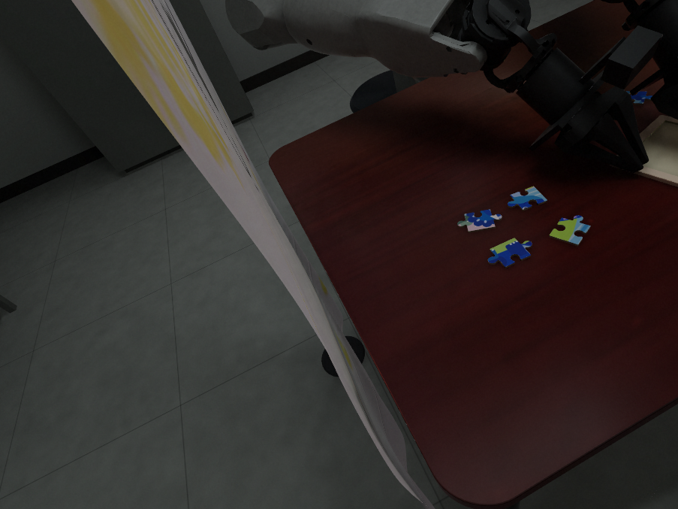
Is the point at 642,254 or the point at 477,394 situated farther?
the point at 642,254

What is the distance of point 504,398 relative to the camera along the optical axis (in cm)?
31.7

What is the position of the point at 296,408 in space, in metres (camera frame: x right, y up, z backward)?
(-0.120, -0.450, -1.194)

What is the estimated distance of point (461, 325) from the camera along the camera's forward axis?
0.37 m

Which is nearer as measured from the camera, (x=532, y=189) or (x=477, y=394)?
(x=477, y=394)

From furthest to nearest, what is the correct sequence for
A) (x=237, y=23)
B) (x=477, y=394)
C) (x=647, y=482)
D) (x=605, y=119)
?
(x=647, y=482)
(x=237, y=23)
(x=605, y=119)
(x=477, y=394)

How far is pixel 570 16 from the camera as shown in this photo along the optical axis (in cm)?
72.3

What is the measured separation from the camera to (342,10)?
1.738 feet

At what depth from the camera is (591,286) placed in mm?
358

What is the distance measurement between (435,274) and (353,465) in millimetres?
802

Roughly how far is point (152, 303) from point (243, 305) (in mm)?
441

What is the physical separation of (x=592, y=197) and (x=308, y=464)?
3.148ft

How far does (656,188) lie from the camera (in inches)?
16.07

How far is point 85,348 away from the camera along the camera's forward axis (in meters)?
1.66

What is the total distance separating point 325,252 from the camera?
0.50 metres

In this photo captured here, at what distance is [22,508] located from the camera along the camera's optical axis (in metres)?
1.26

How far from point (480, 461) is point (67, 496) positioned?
55.65 inches

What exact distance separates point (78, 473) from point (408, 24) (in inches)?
59.26

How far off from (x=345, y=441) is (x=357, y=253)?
0.78 metres

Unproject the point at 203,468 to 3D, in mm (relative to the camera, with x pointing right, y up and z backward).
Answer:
(-372, -599, -1161)

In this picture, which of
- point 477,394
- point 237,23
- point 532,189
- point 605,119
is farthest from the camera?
point 237,23

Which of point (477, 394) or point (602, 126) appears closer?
point (477, 394)

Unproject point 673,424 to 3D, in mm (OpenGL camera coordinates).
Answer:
(757, -384, -862)
